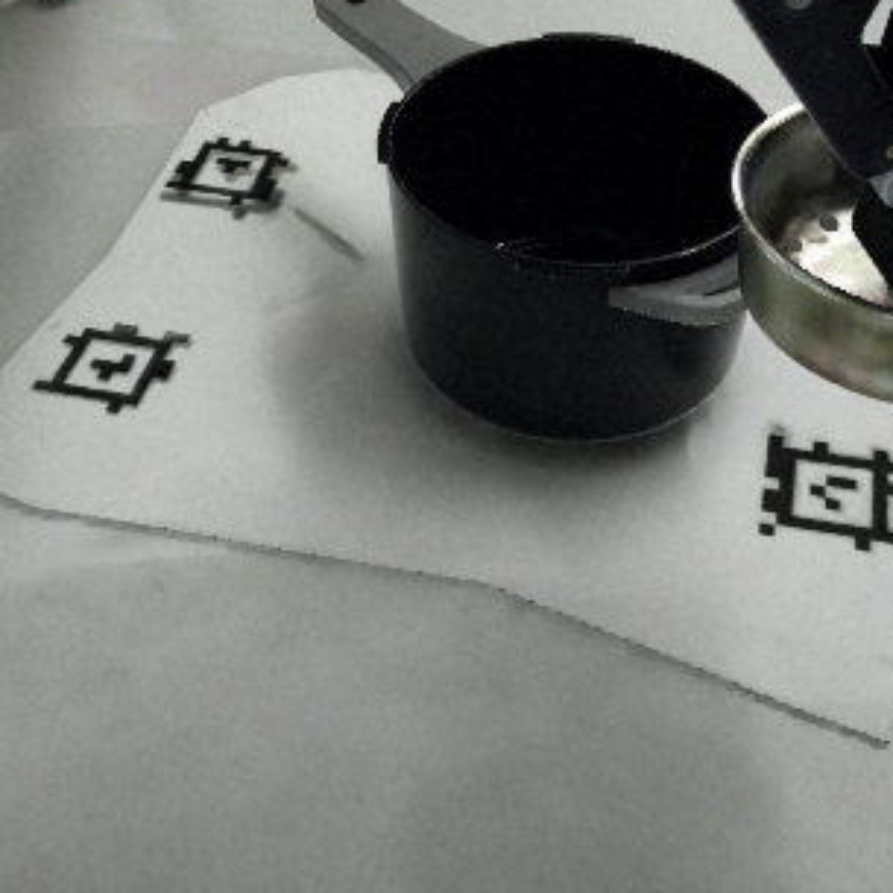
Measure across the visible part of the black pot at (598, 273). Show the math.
Actual size ≈ 12.6 cm
Opposite edges: (474, 415), (557, 32)
Size in the image = sqrt((557 - 474)^2 + (415 - 32)^2) = 392 px
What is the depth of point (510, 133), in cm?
48.5
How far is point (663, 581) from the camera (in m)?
0.40
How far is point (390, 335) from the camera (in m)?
0.48
